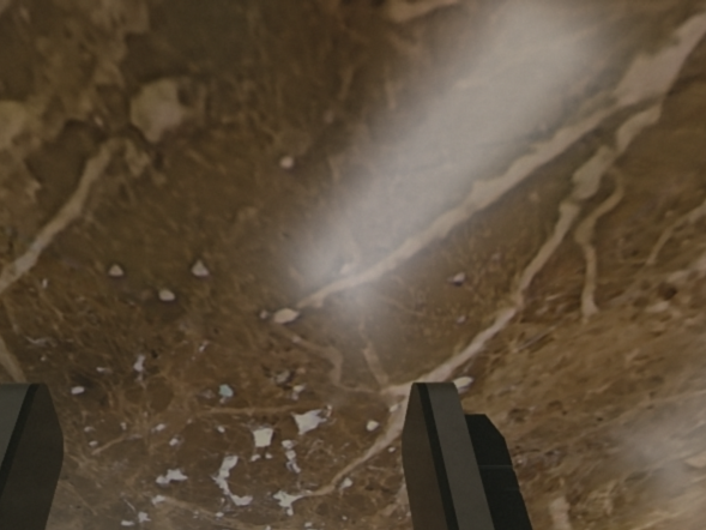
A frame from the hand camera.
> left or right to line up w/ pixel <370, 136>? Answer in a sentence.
With the gripper as reference, pixel <370, 136> sits to the right.
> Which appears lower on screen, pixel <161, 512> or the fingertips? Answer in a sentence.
In the shot, pixel <161, 512> appears lower than the fingertips.
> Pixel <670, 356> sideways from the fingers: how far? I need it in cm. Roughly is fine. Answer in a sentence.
For the fingers to line up with pixel <670, 356>, the hand should shift 12 centimeters to the right.
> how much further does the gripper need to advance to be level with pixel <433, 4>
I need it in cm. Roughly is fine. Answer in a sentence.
Ignoring sideways offset, pixel <433, 4> is ahead of the fingertips along the tool axis by 5 centimeters.
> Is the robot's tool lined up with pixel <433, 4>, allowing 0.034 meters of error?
No
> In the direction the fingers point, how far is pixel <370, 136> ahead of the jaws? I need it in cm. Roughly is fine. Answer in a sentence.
Counting only the direction the gripper points, pixel <370, 136> is ahead of the jaw tips by 5 centimeters.
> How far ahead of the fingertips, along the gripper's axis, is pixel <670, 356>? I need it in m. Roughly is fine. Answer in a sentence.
Along the tool axis, pixel <670, 356> sits beyond the tool tip by 0.05 meters.
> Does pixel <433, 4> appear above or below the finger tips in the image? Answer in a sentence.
Pixel <433, 4> appears above the finger tips in the image.
